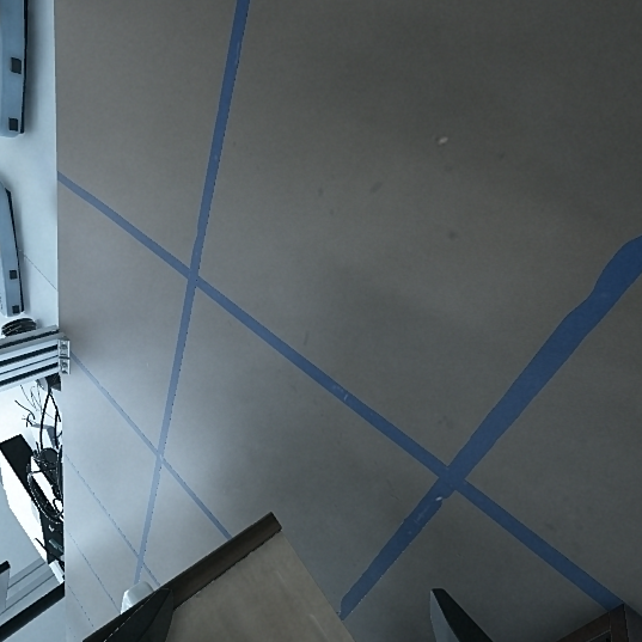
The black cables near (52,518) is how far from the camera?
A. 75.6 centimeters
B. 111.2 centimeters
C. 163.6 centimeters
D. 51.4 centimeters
A
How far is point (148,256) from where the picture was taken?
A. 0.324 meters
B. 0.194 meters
A
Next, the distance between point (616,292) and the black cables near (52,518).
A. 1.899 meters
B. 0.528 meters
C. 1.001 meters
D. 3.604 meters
C
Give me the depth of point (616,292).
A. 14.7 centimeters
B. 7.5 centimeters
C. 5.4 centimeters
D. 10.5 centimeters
A
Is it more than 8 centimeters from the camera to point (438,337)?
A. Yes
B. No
A
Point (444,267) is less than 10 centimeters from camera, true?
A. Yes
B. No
B
